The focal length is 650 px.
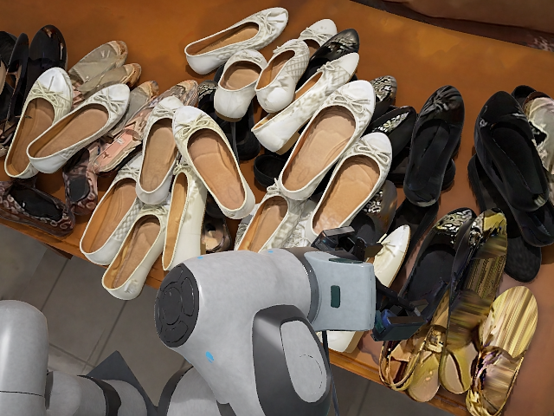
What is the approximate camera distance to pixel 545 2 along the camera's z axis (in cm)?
114.1

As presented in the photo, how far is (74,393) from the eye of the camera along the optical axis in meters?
0.942

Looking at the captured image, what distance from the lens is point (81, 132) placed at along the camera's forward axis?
1.336m

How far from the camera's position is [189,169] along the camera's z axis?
3.894ft

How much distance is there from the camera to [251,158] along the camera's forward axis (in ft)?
4.255

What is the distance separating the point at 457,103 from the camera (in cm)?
116.4

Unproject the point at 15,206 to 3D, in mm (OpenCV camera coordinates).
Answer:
(-553, -3, 1367)

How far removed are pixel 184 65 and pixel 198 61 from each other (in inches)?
3.20

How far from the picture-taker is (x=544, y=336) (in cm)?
105.4

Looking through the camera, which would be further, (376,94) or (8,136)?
(8,136)

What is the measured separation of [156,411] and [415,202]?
576mm

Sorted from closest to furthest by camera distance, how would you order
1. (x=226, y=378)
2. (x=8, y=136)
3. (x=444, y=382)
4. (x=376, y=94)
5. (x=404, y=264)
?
(x=226, y=378)
(x=444, y=382)
(x=404, y=264)
(x=376, y=94)
(x=8, y=136)

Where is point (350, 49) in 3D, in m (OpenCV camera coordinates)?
(0.142, -0.306, 1.257)

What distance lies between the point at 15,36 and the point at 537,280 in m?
1.252

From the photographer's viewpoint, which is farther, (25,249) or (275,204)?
(25,249)

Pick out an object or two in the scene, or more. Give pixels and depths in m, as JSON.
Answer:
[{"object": "black flat", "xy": [425, 185], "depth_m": 1.071}, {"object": "white ballet flat", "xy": [216, 169], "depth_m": 1.170}]

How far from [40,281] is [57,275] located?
6.4 centimetres

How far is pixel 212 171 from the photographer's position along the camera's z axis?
46.03 inches
